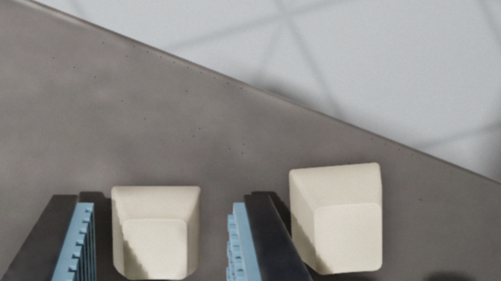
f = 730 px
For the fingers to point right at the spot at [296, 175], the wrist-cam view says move up.
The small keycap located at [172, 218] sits 0.9cm from the gripper's fingertips.
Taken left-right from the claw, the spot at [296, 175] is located 2.7cm right.
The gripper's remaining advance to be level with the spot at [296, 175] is 1.6cm.
